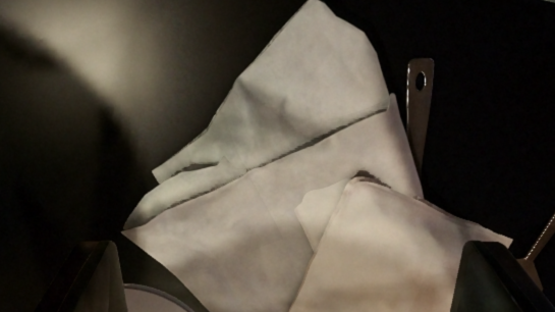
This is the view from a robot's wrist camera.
What distance is the spot at pixel (451, 256) from the camera at? -> 390 mm
distance from camera to the white towels @ (324, 112)? -> 369 mm
How far does the spot at pixel (451, 256) sit from the white towels @ (324, 112)? -> 153 mm
Let me know the depth of the spot at pixel (304, 166). -> 374 mm
Depth to the spot at pixel (336, 16), please. -> 339 mm
How far from the camera would you say the spot at pixel (119, 207) is? -> 415 mm
the depth at the spot at pixel (524, 136)? -> 388 mm
